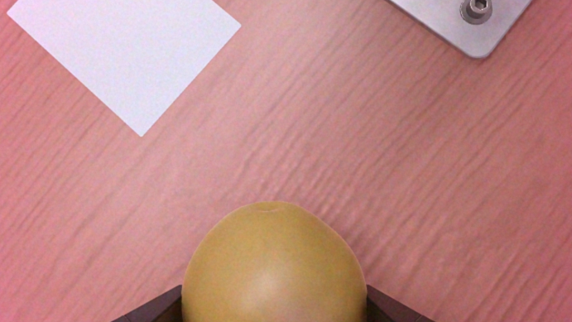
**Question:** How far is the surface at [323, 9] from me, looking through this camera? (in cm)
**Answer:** 24.5cm.

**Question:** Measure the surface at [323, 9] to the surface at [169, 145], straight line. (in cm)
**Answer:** 10.3cm.

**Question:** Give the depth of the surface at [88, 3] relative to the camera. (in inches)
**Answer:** 10.0in.

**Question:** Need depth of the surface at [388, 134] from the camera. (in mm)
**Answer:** 236mm.

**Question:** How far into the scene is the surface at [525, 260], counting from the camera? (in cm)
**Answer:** 22.6cm.

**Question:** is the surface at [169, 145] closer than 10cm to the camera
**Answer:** Nope.

